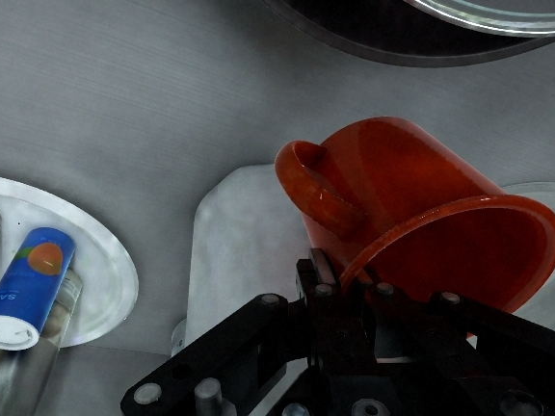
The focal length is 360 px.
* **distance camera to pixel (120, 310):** 35.1 centimetres.
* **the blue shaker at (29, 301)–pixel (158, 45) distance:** 19.6 centimetres.
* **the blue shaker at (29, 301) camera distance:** 24.3 centimetres.
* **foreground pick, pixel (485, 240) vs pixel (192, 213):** Pixel (485, 240).
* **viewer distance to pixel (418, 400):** 8.1 centimetres.
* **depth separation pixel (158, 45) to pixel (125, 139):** 3.5 centimetres.
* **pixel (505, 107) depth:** 29.2 centimetres.
